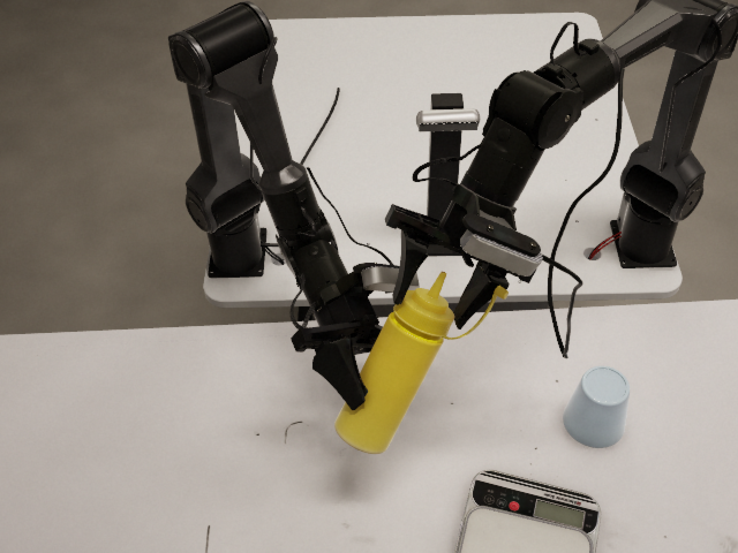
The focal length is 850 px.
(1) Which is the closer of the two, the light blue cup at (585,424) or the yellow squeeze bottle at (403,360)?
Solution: the yellow squeeze bottle
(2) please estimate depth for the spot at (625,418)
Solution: 101.3 cm
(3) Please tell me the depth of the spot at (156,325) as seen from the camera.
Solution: 212.2 cm
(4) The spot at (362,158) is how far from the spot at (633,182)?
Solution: 44.7 cm
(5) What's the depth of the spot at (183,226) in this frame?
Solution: 235.0 cm
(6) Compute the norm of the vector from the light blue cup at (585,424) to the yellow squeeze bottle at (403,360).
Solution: 27.7 cm
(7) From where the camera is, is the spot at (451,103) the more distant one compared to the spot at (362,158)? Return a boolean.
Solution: false
